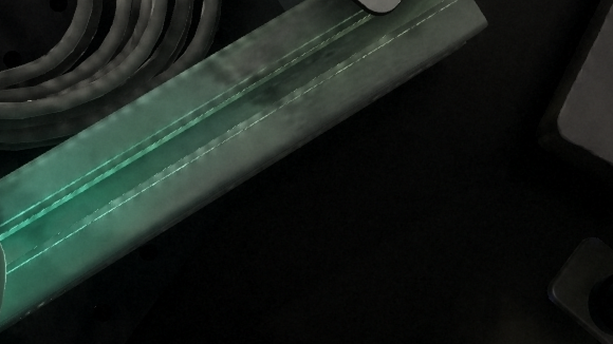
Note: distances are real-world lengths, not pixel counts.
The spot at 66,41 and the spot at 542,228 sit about 18.5 centimetres from each other.
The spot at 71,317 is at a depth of 49.2 centimetres.
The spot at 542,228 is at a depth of 53.8 centimetres.
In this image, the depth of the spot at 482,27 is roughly 49.5 centimetres.
